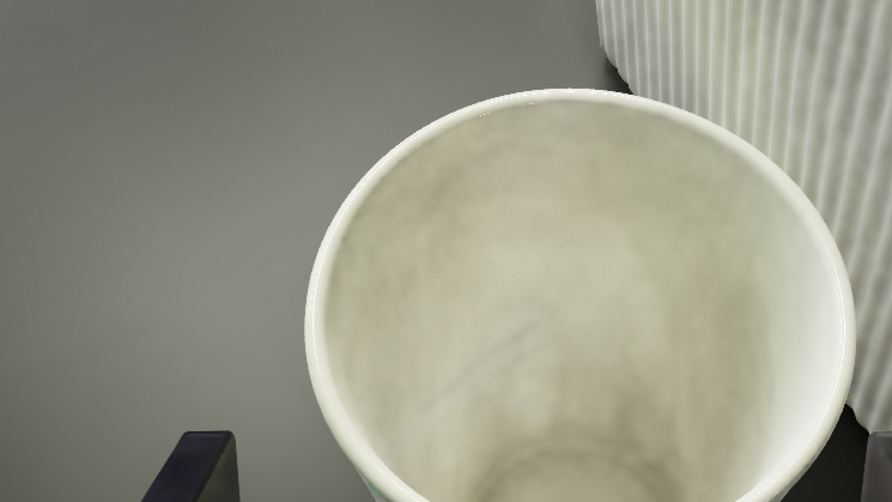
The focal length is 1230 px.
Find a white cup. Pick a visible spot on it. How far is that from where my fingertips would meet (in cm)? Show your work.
Where the fingertips would meet: pixel (550, 448), depth ≈ 18.5 cm
White cup: pixel (581, 302), depth ≈ 24.9 cm
Ahead = object depth − fingertip depth = 24.9 − 18.5 = 6.4 cm
Right of the fingertips ≈ 0.8 cm
Down from the fingertips ≈ -2.4 cm
Total distance = √(ahead² + right² + down²) = √(6.4² + 0.8² + (-2.4)²) = 6.9 cm
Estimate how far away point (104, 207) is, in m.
0.33
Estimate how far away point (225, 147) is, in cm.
34.1
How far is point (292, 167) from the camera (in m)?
0.34
